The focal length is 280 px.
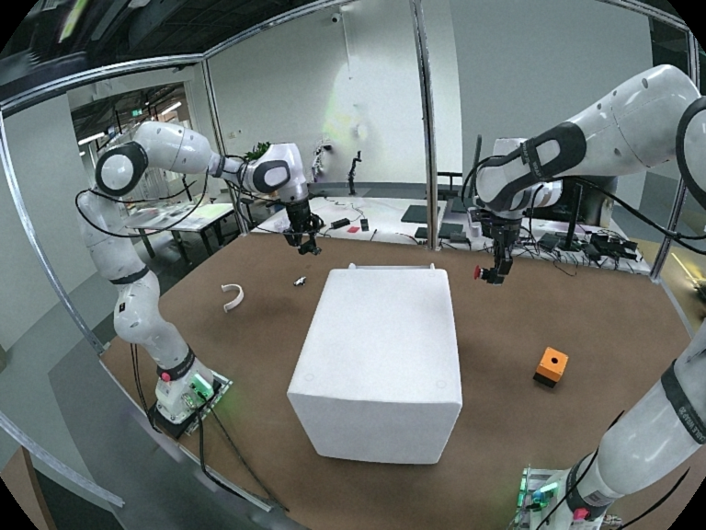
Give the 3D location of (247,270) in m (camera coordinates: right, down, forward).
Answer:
(-0.524, 0.025, 1.346)

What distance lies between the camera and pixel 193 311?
3.620 feet

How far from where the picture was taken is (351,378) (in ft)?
1.360

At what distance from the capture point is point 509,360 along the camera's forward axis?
2.322 feet

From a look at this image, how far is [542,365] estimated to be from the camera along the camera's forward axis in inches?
23.45

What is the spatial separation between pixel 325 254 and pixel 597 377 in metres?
1.230

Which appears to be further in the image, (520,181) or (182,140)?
(182,140)

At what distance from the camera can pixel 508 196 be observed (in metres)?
0.406

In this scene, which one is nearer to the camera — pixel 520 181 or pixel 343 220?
pixel 520 181

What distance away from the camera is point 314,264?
1.306 m

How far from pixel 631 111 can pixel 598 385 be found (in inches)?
29.49

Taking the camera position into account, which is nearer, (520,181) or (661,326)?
(520,181)

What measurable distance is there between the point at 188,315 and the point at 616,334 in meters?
1.682

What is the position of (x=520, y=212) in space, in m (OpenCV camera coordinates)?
(0.365, -0.115, 0.535)

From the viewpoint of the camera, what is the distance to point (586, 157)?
251 mm

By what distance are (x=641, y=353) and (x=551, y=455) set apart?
531mm

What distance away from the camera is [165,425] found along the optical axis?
608mm
